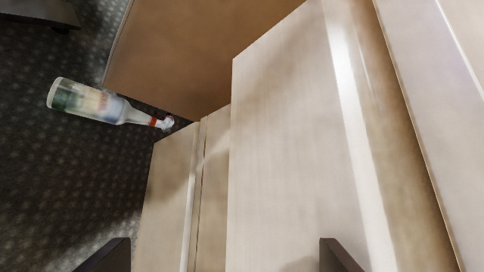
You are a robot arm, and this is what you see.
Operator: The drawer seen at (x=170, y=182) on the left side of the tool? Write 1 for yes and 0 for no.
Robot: 1
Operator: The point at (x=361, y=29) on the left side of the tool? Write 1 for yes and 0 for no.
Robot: 0
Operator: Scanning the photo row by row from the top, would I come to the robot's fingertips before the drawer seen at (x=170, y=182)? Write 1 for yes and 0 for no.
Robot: 0
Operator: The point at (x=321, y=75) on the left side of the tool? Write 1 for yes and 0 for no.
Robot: 0
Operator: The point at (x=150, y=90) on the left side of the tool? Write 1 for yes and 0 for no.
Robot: 1
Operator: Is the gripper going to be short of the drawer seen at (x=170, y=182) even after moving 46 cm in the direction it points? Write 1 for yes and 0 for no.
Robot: 0
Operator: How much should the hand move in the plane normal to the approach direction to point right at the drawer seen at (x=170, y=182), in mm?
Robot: left by 154 mm; down by 52 mm
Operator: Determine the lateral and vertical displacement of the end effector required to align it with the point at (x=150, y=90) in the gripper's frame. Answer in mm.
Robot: left by 230 mm; up by 173 mm
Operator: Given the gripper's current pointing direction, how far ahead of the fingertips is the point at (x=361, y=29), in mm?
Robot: 16 mm
